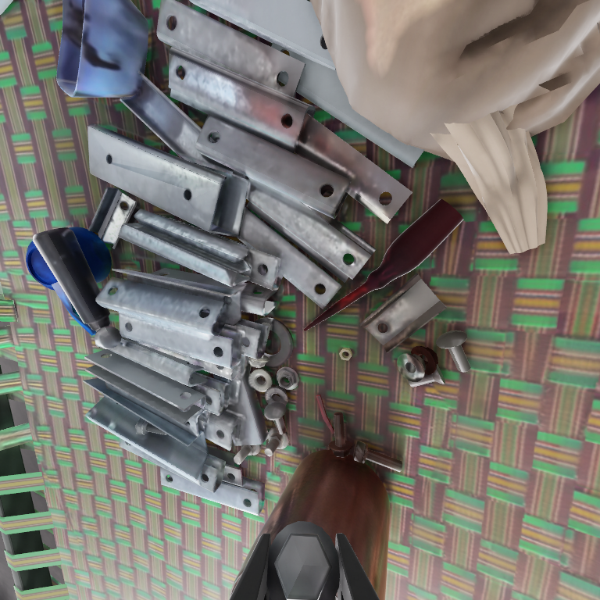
Projected onto the approach axis, the distance from the fingertips to the loose bolt seen at (339,444) comes to 180 millimeters.
The fingertips would draw even with the small bracket seen at (393,312) after a forward move of 172 millimeters.
Centering the tool tip on the loose bolt seen at (339,444) calls for a sideways translation of 40 millimeters to the right.
Along its own axes, the gripper should go toward the small bracket seen at (393,312) by 85 millimeters to the right and 50 millimeters up.
Seen from the wrist camera, the blue container seen at (106,32) sits off the gripper axis vertically, at 281 millimeters up.
